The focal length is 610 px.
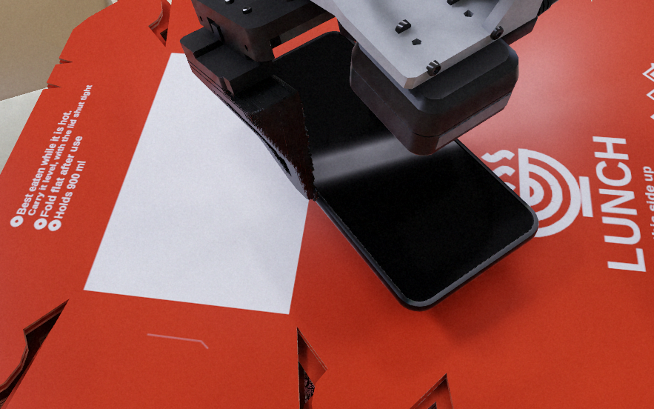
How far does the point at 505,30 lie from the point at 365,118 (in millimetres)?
133

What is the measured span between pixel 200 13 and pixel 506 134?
17.8 centimetres

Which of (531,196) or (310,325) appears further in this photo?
(531,196)

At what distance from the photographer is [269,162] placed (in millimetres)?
331

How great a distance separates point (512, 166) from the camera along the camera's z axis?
0.32m

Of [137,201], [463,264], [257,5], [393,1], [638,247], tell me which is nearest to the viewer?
[393,1]

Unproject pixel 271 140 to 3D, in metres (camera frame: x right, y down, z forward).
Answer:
(-0.021, -0.025, 0.234)

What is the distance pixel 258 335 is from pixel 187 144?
0.396 ft

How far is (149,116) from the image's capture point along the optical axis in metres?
0.35

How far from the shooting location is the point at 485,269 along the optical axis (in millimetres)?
265

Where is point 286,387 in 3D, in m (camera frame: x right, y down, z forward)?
(-0.018, 0.080, 0.266)

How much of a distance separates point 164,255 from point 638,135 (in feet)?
0.85

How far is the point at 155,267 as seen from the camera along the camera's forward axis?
0.982 ft

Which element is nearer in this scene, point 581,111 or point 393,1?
point 393,1

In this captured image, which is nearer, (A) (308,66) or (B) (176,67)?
(A) (308,66)

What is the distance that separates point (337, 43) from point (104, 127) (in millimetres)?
143

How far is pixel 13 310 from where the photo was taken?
29.0 cm

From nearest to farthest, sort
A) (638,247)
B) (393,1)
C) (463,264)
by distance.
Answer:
(393,1), (463,264), (638,247)

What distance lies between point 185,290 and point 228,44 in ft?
0.40

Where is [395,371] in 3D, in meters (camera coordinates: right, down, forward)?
(0.030, 0.073, 0.268)

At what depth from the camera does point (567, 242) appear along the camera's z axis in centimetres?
29.8

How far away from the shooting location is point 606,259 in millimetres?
293

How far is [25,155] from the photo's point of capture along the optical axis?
1.114 feet
